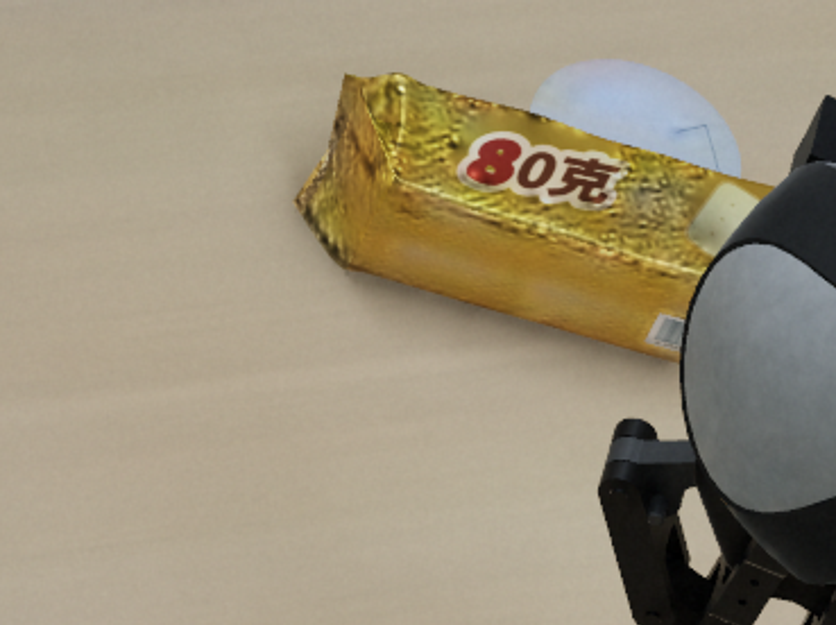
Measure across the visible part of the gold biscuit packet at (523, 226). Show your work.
Physical span ~ 6.9 cm
Opposite edges: (498, 312), (555, 120)
Span in the image = sqrt((555 - 498)**2 + (312 - 120)**2) = 200 px
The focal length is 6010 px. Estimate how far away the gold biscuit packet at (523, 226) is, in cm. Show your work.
Depth = focal length * physical span / span in the image = 6010 * 6.9 / 200 = 207.3 cm
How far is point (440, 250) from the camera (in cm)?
201.6
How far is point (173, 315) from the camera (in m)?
1.991
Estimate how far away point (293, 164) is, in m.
2.053
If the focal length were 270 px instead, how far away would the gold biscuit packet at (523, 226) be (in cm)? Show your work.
Depth = focal length * physical span / span in the image = 270 * 6.9 / 200 = 9.3 cm
